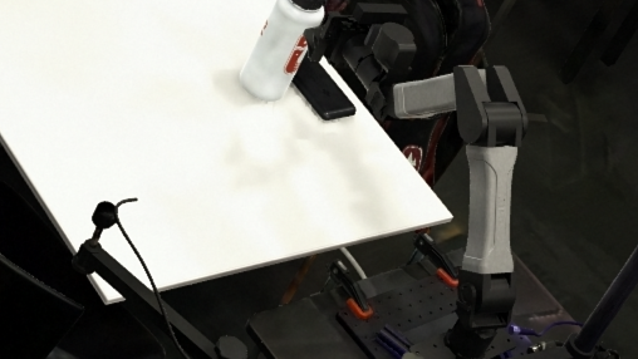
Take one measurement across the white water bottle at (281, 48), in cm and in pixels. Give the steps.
Real size ≈ 8.9 cm
Edge pixels: (258, 37), (302, 58)
Size in pixels = √((302 − 258)² + (58 − 37)²) = 49 px
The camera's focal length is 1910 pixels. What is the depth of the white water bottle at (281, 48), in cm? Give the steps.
Depth = focal length × real size ÷ size in pixels = 1910 × 8.9 ÷ 49 = 346.9 cm
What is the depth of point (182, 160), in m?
3.282
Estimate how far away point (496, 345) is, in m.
3.024
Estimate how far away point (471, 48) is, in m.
3.679
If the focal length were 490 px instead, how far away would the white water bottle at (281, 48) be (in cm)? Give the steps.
Depth = focal length × real size ÷ size in pixels = 490 × 8.9 ÷ 49 = 89.0 cm
